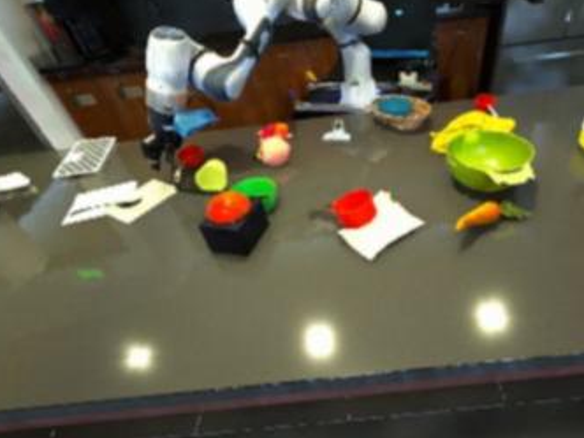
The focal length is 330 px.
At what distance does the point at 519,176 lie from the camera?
59.3 cm

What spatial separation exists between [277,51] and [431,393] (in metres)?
2.471

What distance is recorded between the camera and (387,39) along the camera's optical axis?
170.7cm

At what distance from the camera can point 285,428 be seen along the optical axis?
1294 mm

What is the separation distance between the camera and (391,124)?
1.024 m

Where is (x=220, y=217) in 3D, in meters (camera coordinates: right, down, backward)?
(-0.123, -0.009, -0.685)

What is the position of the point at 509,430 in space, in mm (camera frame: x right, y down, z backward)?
(798, 751, -1065)

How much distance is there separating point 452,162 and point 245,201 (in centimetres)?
46.9

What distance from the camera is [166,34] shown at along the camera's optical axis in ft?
2.521

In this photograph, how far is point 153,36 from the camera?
768 mm

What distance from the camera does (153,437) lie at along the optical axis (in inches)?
55.71

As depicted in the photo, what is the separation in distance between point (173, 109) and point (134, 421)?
1297 millimetres

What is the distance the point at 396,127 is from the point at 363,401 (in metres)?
1.058

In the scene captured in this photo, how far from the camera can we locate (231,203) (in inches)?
27.02
